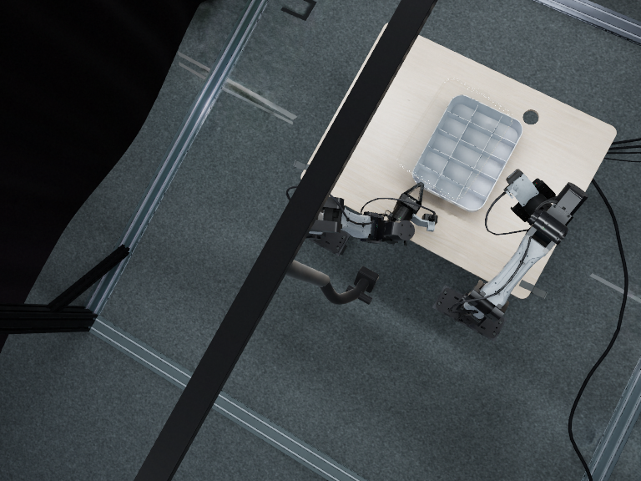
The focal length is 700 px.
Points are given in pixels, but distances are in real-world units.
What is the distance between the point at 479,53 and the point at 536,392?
135.2cm

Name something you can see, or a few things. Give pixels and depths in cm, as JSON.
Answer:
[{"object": "clear plastic lid", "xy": [452, 112], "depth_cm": 205.7}]

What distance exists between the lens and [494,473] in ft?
8.599

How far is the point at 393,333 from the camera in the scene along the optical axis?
2.737 m

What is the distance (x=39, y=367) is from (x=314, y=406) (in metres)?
1.186

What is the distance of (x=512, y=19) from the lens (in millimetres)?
2806

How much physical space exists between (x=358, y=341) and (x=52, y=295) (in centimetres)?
132.6

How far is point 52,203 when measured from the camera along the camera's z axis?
2.810 metres

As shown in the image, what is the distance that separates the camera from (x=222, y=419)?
2802 mm

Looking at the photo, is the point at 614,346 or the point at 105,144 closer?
the point at 614,346

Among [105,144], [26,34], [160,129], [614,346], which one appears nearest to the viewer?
[26,34]

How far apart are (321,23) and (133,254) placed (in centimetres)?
125.4

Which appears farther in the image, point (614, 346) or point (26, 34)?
point (614, 346)

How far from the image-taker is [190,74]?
117.75 inches

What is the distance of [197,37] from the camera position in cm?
300.5

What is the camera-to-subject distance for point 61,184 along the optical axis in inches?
107.08

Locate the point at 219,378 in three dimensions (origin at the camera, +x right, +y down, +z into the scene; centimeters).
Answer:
(-12.4, 17.0, 85.7)

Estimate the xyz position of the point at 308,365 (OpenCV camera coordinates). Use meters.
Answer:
(-0.048, 0.497, 2.774)
